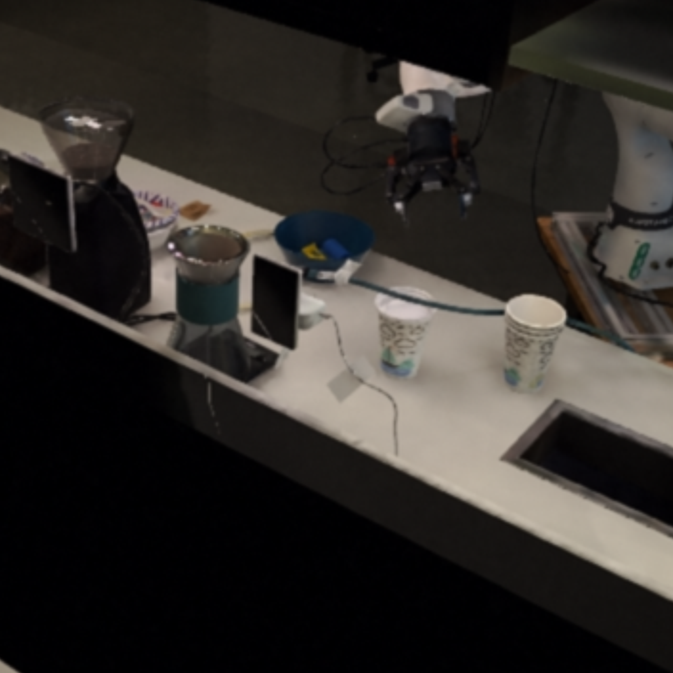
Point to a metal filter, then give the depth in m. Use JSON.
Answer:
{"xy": [217, 245], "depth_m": 1.646}

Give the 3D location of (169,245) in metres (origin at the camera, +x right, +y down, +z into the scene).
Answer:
(-0.229, -0.124, 1.591)

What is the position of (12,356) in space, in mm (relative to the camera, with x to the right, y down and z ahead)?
(-516, 32, 1846)

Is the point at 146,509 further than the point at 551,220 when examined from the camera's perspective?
No

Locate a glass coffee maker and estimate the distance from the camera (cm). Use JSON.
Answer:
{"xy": [213, 337], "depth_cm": 163.6}

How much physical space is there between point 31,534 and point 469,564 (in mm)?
940

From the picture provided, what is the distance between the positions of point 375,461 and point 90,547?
71.2 cm

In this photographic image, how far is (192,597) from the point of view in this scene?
185.0cm

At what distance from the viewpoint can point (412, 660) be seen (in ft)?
5.256

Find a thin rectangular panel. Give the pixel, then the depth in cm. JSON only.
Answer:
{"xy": [37, 220], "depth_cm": 164.9}

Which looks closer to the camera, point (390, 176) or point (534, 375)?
point (534, 375)

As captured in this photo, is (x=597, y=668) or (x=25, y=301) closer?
(x=597, y=668)

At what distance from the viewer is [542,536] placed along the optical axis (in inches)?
53.52

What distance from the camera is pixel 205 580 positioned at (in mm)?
1807

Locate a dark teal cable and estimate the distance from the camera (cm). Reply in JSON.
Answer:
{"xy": [345, 278], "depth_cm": 153.6}

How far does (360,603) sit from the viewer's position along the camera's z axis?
1.613m

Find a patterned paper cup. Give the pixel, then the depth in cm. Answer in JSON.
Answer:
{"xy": [398, 352], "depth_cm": 174.5}

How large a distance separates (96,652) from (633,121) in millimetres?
1368

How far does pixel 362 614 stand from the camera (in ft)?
5.319

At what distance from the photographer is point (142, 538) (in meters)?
1.858

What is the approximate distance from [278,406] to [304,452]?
7.0 cm

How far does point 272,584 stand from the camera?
5.614ft
